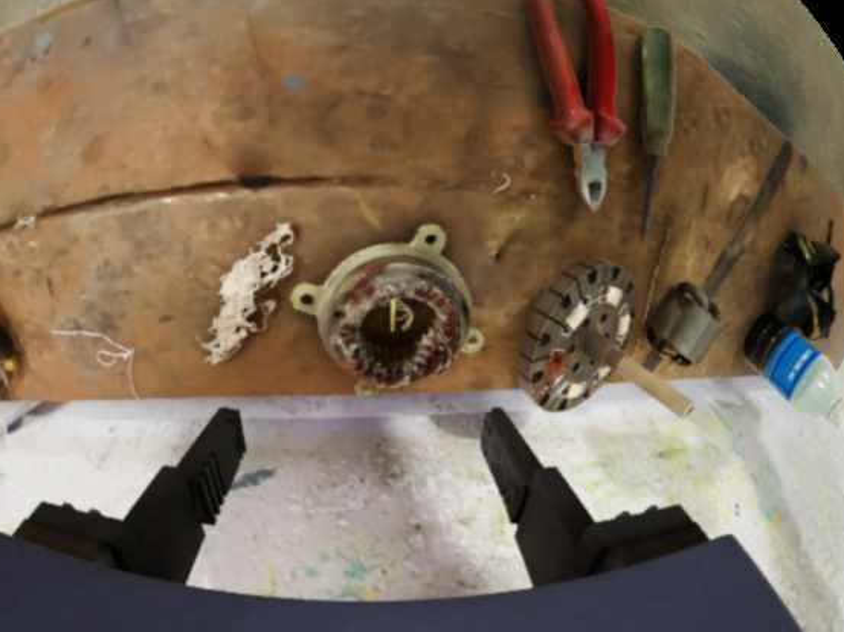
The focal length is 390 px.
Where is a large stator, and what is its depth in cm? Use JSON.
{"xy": [408, 364], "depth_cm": 26.7}
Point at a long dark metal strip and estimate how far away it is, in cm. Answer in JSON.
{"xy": [768, 191], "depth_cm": 22.0}
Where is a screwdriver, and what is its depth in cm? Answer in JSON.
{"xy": [663, 54], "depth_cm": 14.7}
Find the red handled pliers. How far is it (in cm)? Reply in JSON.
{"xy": [588, 141], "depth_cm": 19.1}
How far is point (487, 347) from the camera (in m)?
0.308
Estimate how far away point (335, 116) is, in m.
0.199
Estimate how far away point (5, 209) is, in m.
0.191
